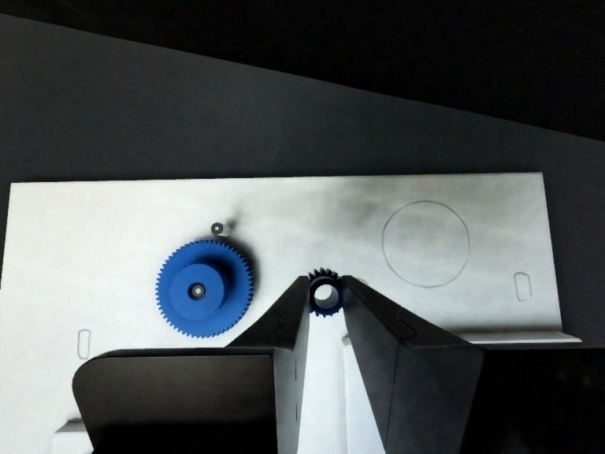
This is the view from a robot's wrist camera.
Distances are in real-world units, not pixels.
Distance from the point at (574, 277) to the point at (173, 169)? Answer: Approx. 30.4 centimeters
Estimate the distance from the camera to the point at (328, 412). Answer: Approx. 15.9 centimeters
How far from the camera would you say the point at (282, 180) is? Answer: Approx. 17.4 centimeters
